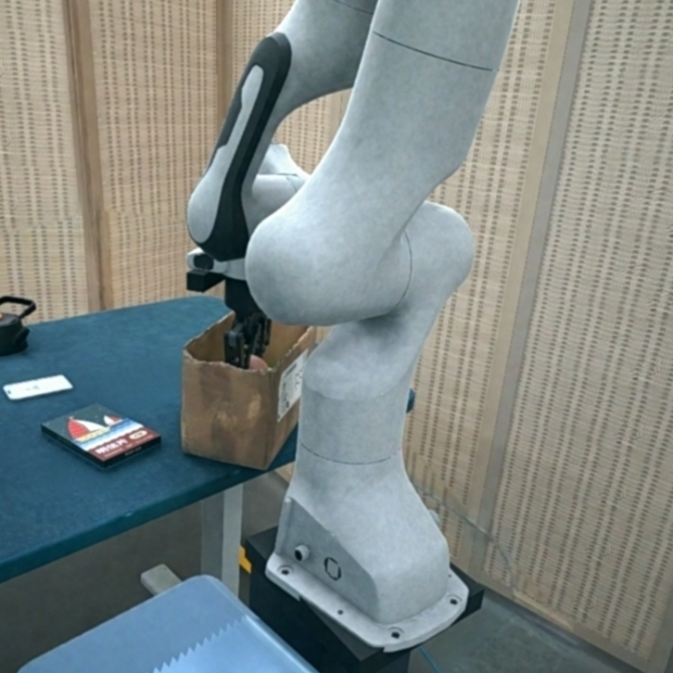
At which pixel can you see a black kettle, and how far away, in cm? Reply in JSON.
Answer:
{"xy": [14, 341], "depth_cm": 120.3}

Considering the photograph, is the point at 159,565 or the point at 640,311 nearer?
the point at 640,311

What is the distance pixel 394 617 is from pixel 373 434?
0.570ft

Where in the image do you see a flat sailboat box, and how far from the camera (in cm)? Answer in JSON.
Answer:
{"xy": [104, 437], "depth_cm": 92.6}

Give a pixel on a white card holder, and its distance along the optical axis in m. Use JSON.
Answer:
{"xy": [31, 387], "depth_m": 1.085}

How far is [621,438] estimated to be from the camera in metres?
1.441

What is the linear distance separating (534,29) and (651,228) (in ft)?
1.571

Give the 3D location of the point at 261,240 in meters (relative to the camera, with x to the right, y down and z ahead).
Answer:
(-0.062, -0.080, 0.545)

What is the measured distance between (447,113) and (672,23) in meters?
0.971

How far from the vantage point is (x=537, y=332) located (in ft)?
4.954

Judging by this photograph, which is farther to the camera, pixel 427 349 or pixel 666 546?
pixel 427 349

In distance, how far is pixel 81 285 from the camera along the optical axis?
1.763 metres

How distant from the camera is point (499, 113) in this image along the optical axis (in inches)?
56.75

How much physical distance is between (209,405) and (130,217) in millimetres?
1091

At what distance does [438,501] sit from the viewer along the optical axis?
178.7 cm

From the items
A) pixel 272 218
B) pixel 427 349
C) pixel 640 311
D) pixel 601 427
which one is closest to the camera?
pixel 272 218

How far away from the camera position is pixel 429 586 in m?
0.641

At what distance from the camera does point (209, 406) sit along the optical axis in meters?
0.897

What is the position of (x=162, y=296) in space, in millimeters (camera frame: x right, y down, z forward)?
(-532, -123, 2010)

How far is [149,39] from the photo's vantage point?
1733 mm
